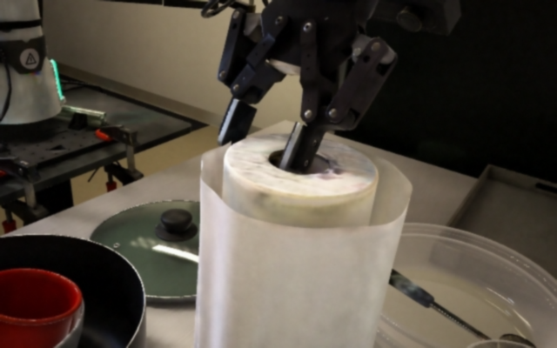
closest to cam between the surface at (267, 259) and the long utensil seen at (424, 299)?
a) the long utensil seen at (424, 299)
b) the surface at (267, 259)
Answer: b) the surface at (267, 259)
Pick the farther one: the surface at (124, 308) or the surface at (499, 92).
a) the surface at (124, 308)
b) the surface at (499, 92)
Answer: b) the surface at (499, 92)
the depth at the surface at (128, 147)?
a) 34 inches
b) 22 inches
Answer: a) 34 inches
For this image, is the surface at (372, 125) less than 30 inches away from the camera?
a) Yes
b) No
Answer: b) No
In terms of distance from the camera, does the surface at (446, 165) exceed the surface at (537, 29)?
a) No
b) Yes
Answer: b) Yes
Estimate how far the long utensil seen at (424, 299) lies from the surface at (128, 147) in the physical scene.
a) 5 inches
b) 23 inches
c) 2 inches
d) 11 inches
Answer: b) 23 inches
